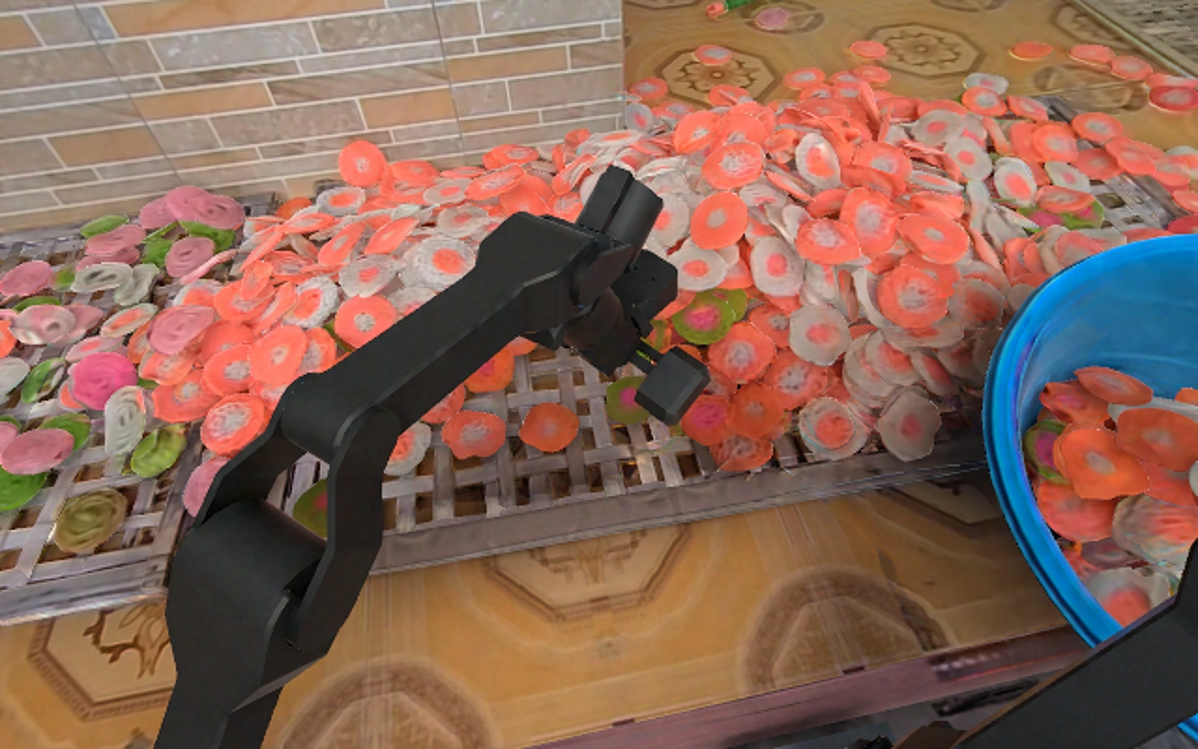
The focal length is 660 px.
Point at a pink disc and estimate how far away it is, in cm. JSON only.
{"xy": [57, 442], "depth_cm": 68.5}
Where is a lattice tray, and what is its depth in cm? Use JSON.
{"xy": [21, 596], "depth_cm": 59.5}
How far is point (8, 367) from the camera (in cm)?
74.0
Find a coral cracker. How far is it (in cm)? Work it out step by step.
Pixel: (948, 246)
Edge pixels: (900, 221), (965, 253)
Size in pixels = √((965 − 900)² + (253 − 221)²) = 72 px
True size ≈ 7.4 cm
Depth = focal length × true size / size in pixels = 660 × 7.4 / 72 = 67.8 cm
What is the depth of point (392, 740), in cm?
53.1
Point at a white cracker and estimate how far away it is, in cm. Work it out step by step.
Pixel: (824, 173)
Edge pixels: (807, 134), (825, 188)
Size in pixels = √((825 − 807)² + (188 − 134)²) = 57 px
True size ≈ 6.9 cm
Depth = focal length × true size / size in pixels = 660 × 6.9 / 57 = 79.9 cm
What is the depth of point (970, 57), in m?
1.207
